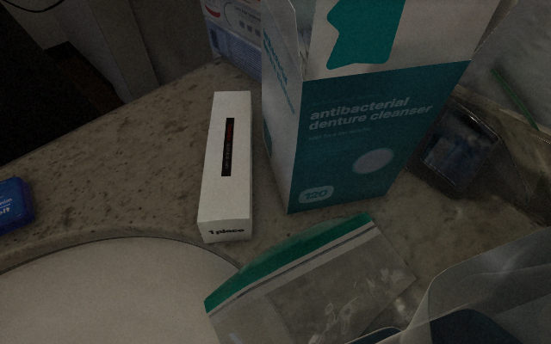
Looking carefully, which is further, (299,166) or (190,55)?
(190,55)

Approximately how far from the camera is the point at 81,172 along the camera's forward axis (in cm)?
31.4

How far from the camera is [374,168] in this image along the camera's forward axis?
0.251 meters

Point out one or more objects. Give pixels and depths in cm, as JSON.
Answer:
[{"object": "small white box", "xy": [224, 199], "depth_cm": 24.9}, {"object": "clear zip bag", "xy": [314, 281], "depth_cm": 24.5}]

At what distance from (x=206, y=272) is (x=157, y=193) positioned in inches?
3.73

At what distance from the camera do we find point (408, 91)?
0.184m

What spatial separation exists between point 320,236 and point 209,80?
25.7 cm

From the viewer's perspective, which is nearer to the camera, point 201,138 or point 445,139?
point 445,139

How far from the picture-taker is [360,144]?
0.219 metres

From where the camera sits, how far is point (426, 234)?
27.8 cm

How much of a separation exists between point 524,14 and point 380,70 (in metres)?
0.161

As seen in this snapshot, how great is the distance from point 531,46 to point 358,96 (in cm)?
17.3

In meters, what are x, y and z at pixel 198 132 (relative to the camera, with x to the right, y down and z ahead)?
(-0.088, -0.045, 0.349)

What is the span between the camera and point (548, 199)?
0.275 metres

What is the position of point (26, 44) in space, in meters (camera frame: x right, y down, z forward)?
(-0.465, -0.239, 0.569)

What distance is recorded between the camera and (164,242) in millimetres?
309

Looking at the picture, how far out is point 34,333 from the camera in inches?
12.31

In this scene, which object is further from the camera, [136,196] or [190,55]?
[190,55]
